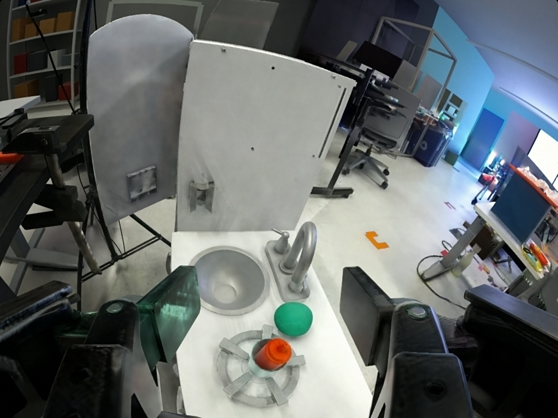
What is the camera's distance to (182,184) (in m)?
0.427

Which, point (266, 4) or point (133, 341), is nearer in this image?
point (133, 341)

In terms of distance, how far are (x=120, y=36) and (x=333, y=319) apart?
27.47 inches

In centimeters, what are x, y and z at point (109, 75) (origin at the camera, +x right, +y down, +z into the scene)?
(-33.7, -26.6, 34.0)

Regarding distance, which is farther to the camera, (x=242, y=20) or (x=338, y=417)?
(x=242, y=20)

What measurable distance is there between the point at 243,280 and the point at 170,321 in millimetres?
458

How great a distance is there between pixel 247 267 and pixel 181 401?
1.042ft

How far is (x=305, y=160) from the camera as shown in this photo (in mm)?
476

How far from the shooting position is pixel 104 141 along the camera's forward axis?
0.417 metres

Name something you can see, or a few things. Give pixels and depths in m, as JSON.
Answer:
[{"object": "grey sink bowl", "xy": [230, 288], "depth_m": 0.492}, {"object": "blue box", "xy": [519, 203], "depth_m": 0.763}, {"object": "faucet handle", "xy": [283, 243], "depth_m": 0.495}, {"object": "green ball", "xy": [294, 324], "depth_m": 0.346}, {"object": "grey faucet", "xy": [308, 233], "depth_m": 0.357}]

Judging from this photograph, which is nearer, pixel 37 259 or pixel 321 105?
pixel 321 105

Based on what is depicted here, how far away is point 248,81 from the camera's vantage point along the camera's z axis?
33.8 cm

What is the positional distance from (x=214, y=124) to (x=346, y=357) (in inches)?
18.49

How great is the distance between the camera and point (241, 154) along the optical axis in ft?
1.389

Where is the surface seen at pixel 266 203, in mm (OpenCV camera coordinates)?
(-28, -12, 521)

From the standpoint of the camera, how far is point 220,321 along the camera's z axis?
36.8 cm

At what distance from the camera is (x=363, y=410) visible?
0.284 metres

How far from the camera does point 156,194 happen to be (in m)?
0.641
